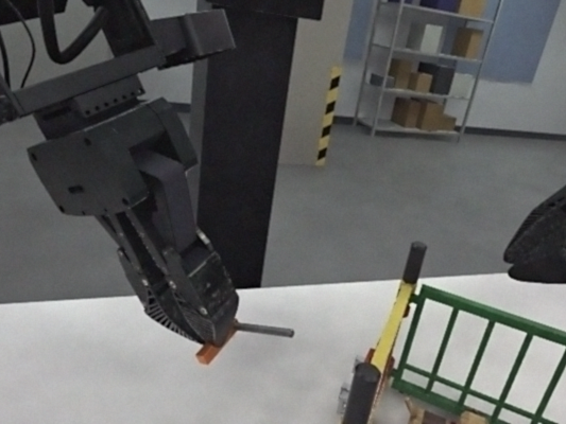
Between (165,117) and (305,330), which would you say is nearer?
(165,117)

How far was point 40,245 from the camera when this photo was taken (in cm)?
203.3

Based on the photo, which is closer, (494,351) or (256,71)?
(494,351)

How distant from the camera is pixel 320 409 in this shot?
0.380 meters

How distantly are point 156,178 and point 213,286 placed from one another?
3.18 inches

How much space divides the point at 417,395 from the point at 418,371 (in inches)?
0.96

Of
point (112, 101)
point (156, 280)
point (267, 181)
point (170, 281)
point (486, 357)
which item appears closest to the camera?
point (112, 101)

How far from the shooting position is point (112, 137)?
0.233 metres

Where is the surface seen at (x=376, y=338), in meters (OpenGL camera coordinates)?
(0.099, -0.135, -0.479)

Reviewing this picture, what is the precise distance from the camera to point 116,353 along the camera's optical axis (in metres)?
0.410

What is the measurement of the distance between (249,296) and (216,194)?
0.367 metres

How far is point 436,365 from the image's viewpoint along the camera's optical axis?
1.254ft

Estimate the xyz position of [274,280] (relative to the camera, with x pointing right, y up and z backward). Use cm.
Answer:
(-3.8, -30.7, -202.9)

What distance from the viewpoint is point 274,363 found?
0.425 meters

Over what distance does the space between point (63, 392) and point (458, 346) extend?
1.260ft

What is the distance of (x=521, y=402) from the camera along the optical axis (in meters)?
0.419

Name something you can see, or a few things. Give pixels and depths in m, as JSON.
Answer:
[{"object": "orange block", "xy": [203, 354], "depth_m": 0.317}, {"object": "panel", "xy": [405, 387], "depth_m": 0.401}]

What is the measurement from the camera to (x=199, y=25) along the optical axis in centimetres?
30.3
